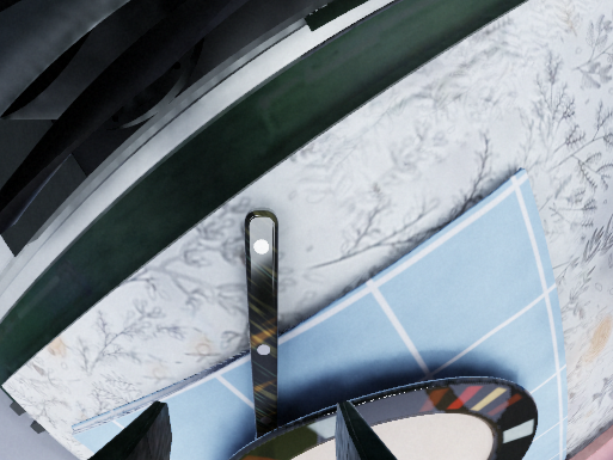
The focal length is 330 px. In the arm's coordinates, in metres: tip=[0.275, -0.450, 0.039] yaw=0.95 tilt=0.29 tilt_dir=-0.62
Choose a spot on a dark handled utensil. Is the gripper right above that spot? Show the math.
Dark handled utensil: at (262, 220)
Spot straight below the gripper: (263, 324)
Error right in the picture ~ 0.000 m
Error up in the picture ~ 0.043 m
Picture right, in the arm's axes = (cos(yaw), sin(yaw)) = (cos(0.95), sin(0.95)) = (0.582, 0.813)
Picture up, in the arm's axes = (-sin(yaw), cos(yaw)) = (-0.813, 0.582)
Move = error right * picture right + error up * picture up = 0.000 * (0.582, 0.813) + 0.043 * (-0.813, 0.582) = (-0.035, 0.025) m
Target = tip + move = (0.275, -0.450) + (-0.035, 0.025) = (0.240, -0.425) m
Length of the move = sqrt((-0.035)**2 + 0.025**2) = 0.043 m
Lined up (within 0.02 m)? 0.043 >= 0.02, so no
